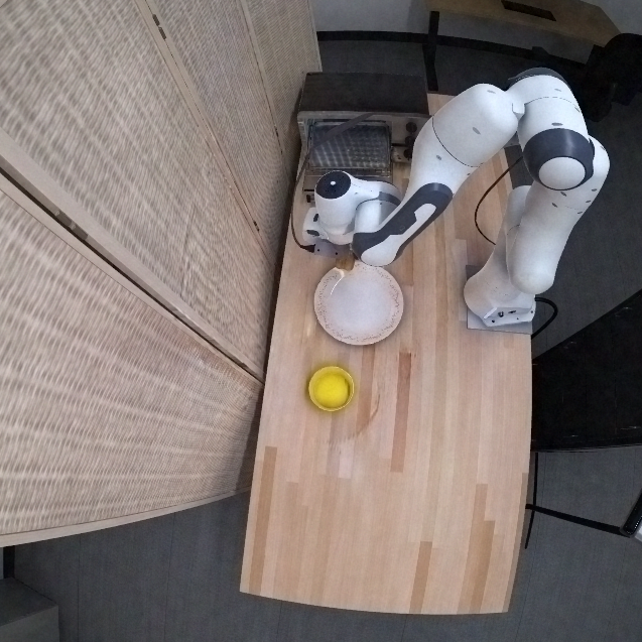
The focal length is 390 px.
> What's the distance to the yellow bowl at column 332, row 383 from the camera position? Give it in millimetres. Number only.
1046
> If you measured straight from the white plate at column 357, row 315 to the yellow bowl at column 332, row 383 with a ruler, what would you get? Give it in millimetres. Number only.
205
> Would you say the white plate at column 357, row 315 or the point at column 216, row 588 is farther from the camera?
point at column 216, row 588
